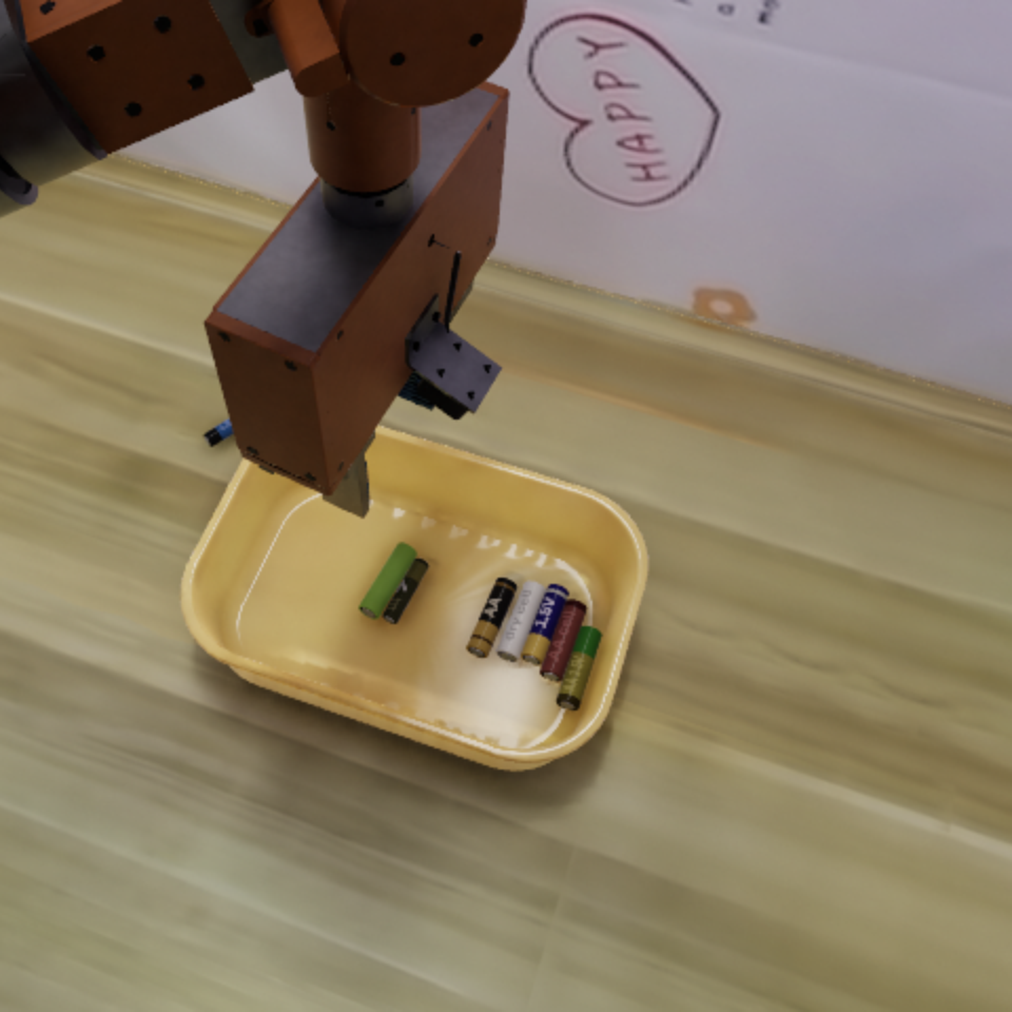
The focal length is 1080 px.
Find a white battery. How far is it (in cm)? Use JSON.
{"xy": [526, 601], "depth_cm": 64.9}
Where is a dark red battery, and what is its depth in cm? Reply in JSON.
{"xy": [549, 669], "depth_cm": 62.8}
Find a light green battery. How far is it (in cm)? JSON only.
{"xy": [382, 597], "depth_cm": 65.1}
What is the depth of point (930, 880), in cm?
58.5
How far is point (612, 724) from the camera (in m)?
0.628
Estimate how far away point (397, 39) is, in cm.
25.3
